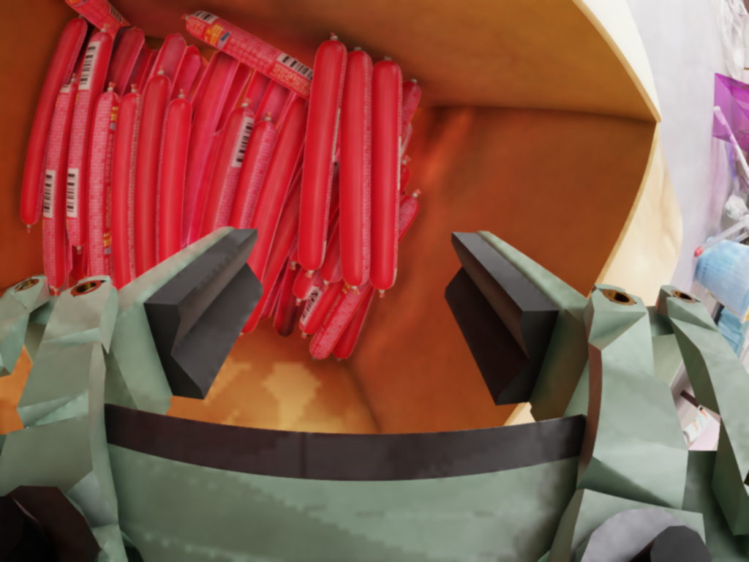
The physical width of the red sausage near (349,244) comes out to 1.7 cm.
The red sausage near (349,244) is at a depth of 19.1 cm.
